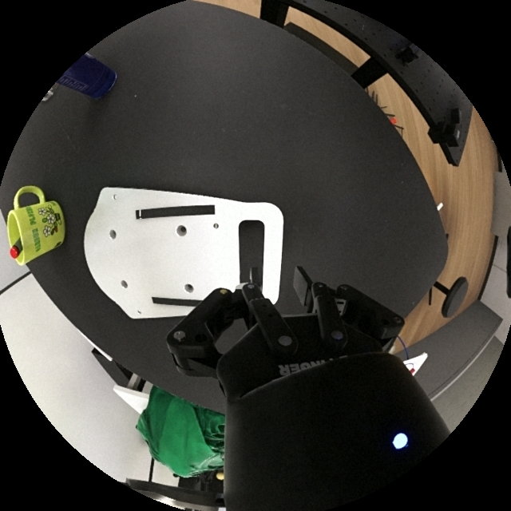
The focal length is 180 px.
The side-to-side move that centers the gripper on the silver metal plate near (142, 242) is 0.150 meters to the left.
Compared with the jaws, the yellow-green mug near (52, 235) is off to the left.
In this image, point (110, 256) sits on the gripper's left.
